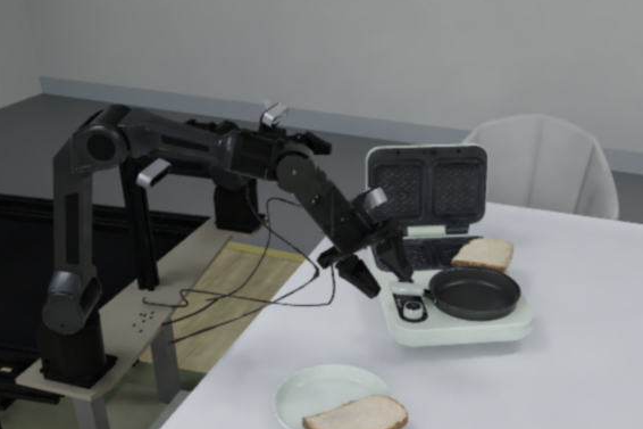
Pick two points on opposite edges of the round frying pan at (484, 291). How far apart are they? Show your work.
True size ≈ 22.6 cm
Opposite edges: (396, 293), (520, 293)
Apparent size = 520 - 396 = 124 px
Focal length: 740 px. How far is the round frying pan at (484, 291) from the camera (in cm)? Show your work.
Distance from the camera = focal length * true size / apparent size = 740 * 22.6 / 124 = 134.9 cm
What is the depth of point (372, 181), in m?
1.488
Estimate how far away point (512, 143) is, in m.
1.962
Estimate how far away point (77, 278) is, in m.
1.093
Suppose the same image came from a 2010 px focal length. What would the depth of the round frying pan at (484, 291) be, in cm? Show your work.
Distance from the camera = focal length * true size / apparent size = 2010 * 22.6 / 124 = 366.3 cm
